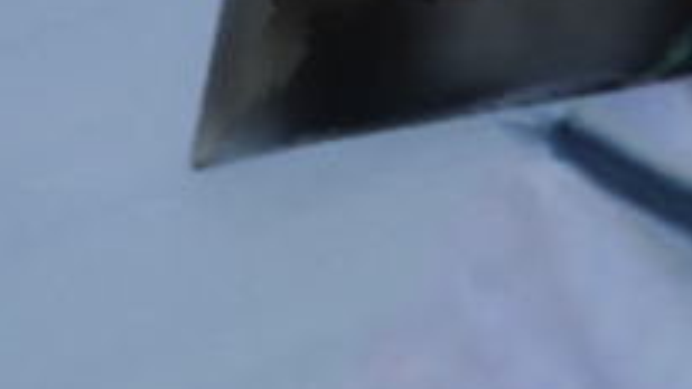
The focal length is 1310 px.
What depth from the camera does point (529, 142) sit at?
0.585 meters

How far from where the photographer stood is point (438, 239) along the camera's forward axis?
54.8cm

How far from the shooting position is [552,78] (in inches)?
21.14

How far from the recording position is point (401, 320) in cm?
52.2

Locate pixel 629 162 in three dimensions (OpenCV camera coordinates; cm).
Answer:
(12.2, -1.4, 57.0)

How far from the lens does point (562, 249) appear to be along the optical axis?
541 mm

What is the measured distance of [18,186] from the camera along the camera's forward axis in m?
0.573

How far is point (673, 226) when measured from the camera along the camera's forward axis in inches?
21.51

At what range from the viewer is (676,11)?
1.687ft

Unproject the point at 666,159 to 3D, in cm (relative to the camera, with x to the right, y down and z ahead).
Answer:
(13.7, -1.5, 56.6)

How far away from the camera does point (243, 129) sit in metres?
0.508
